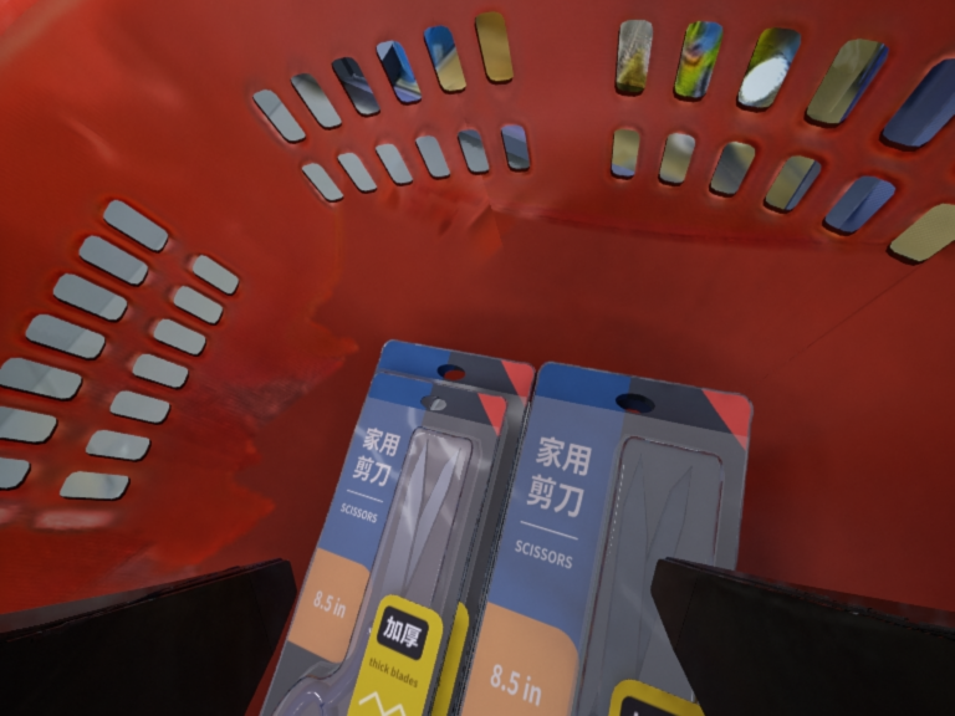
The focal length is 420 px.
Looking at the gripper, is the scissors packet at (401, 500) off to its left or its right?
Left

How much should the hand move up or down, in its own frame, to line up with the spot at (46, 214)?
2.7 in up

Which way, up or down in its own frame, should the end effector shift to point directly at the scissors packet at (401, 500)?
Down

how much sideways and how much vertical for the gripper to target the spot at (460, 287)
0.4 in to the left and 0.6 in up

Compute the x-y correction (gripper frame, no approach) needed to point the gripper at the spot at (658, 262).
3.5 in to the right and 1.7 in up

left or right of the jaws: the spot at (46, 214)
Left

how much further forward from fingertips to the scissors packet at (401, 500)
~3.5 in

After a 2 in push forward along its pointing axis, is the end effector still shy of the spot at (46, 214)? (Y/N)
Y

